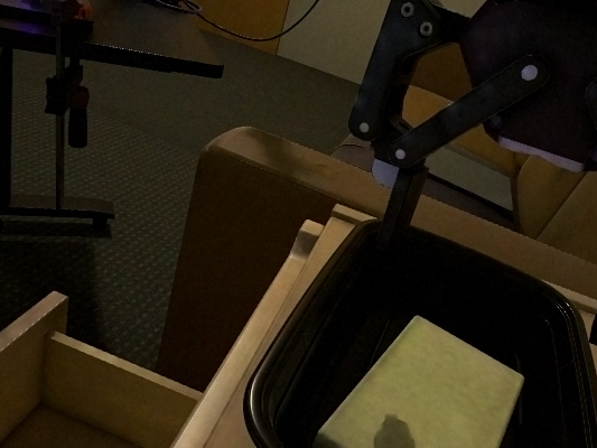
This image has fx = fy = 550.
Between pixel (62,342) and the laptop at (482,189), the nearer to the camera turns out to be pixel (62,342).
The estimated depth of pixel (196,6) from the camera is 0.982 m.
Of pixel (595,406) and pixel (521,150), the more distant from the viewpoint is pixel (595,406).
Pixel (81,305) sits 1.335 m from the camera.
Between pixel (506,206) and pixel (363,110), the more distant from the lens is pixel (506,206).
